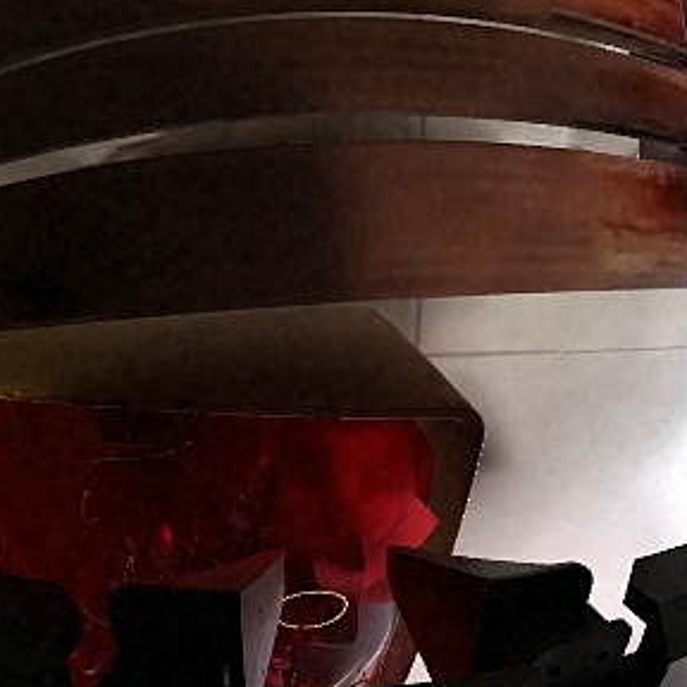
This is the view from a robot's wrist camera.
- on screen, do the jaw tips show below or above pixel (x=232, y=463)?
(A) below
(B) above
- A
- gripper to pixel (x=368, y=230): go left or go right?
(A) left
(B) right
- B
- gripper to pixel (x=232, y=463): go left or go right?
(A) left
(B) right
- A
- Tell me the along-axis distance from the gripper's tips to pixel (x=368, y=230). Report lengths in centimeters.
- 1.4 centimeters
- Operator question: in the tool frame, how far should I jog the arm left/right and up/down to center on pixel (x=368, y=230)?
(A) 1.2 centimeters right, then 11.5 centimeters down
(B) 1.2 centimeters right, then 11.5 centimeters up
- B
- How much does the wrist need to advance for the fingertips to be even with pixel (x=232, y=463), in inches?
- 1.1 inches
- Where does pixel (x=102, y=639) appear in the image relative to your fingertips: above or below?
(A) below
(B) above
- A
